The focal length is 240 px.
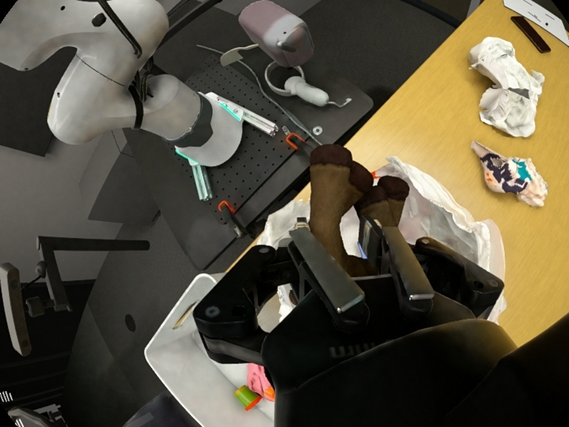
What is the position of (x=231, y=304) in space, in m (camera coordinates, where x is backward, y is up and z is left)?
(-0.080, -0.033, 0.019)

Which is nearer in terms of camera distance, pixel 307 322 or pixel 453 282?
pixel 307 322

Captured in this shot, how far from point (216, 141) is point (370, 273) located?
0.41 meters

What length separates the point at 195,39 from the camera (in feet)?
2.16

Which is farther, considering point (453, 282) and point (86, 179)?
point (86, 179)

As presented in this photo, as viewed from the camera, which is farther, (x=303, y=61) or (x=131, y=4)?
(x=303, y=61)

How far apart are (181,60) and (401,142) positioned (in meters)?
0.77

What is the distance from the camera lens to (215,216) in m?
0.56

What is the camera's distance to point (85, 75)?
191mm

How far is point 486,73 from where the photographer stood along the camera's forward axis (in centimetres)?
30.7

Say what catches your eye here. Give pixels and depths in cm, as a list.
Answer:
- controller [302, 87]: 48.3 cm
- green container [243, 396]: 41.6 cm

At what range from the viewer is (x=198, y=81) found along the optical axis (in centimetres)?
61.0

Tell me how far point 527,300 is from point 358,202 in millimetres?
500

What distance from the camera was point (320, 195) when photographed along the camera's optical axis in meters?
0.14

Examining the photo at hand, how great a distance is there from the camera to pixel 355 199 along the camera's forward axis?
0.16 m

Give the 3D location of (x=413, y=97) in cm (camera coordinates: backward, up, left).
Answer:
(-40.3, 24.4, -27.2)

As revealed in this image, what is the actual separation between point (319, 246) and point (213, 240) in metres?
0.51

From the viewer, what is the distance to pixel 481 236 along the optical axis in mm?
168
